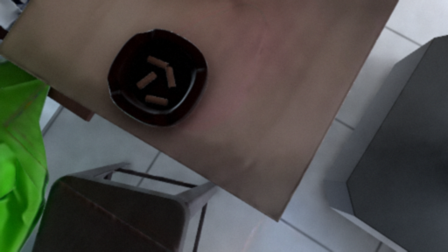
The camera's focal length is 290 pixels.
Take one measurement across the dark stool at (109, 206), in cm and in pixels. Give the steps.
Actual size ~ 38.1 cm
Edges: (44, 206), (207, 206)
Size in the image = 207 - 44 = 163 px
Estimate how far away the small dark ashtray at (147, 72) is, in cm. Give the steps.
Actual size ~ 10.4 cm
Edges: (115, 56), (201, 99)
Size in the image = sqrt((201 - 115)**2 + (99 - 56)**2) = 96 px
Distance from the camera = focal length * actual size / size in the image = 290 * 10.4 / 96 = 31.4 cm
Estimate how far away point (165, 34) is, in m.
0.319
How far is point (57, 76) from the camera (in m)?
0.348
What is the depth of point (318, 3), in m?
0.350
